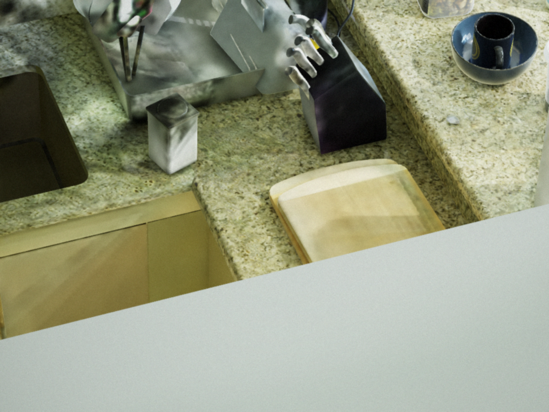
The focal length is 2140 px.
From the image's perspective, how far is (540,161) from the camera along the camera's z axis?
13.585 ft

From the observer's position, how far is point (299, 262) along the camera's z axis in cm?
424.9

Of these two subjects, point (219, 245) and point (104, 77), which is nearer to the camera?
point (219, 245)

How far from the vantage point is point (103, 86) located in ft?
15.13

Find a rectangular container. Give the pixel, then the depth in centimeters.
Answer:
(177, 148), 438.4 centimeters

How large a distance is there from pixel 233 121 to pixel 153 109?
0.794ft

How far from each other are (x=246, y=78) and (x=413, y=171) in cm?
41.6

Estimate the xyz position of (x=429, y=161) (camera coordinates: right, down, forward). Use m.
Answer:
(0.322, -0.092, 4.469)

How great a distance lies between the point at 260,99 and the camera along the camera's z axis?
459.5 cm

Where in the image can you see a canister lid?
(177, 110)

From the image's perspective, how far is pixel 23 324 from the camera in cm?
455.8

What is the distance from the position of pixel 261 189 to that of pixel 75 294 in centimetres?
48.0

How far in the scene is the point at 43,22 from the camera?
4760mm

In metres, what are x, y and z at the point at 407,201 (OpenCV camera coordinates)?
(0.268, -0.009, 4.332)

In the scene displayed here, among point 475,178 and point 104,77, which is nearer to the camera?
point 475,178

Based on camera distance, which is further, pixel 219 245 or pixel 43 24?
pixel 43 24

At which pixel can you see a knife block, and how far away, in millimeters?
(339, 79), 4334 millimeters

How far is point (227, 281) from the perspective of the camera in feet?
14.65

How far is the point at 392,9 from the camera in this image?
4641 mm

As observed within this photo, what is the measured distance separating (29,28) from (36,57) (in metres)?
0.10
